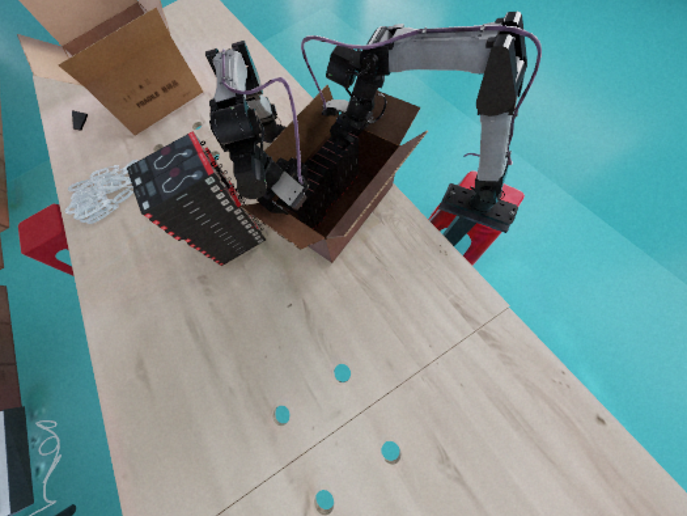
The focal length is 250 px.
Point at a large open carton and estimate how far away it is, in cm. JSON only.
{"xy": [84, 11], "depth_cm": 105.7}
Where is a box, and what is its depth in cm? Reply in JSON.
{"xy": [194, 181], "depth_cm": 55.0}
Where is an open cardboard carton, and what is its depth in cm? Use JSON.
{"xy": [389, 135], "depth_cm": 71.9}
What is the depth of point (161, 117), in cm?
117.8
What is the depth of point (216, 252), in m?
0.789
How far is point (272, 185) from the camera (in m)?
0.582
